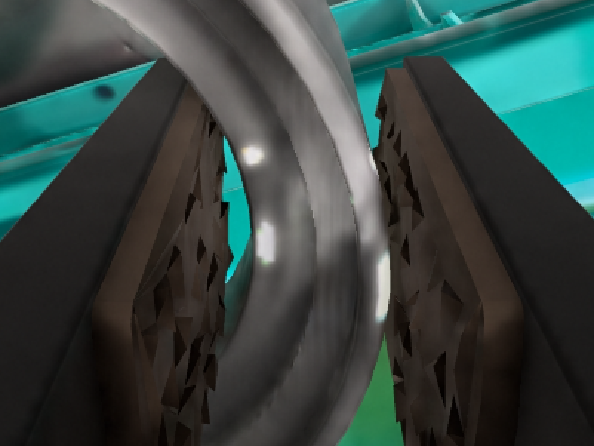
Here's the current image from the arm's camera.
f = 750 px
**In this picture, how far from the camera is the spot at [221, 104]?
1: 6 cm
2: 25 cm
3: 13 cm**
1

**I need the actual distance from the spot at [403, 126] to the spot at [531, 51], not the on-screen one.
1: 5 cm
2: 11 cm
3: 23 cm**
2

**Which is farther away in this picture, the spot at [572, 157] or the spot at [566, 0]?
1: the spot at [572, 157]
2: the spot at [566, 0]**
1

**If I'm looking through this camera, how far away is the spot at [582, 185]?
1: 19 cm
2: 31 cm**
2

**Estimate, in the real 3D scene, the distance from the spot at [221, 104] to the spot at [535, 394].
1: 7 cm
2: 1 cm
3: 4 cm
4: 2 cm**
3

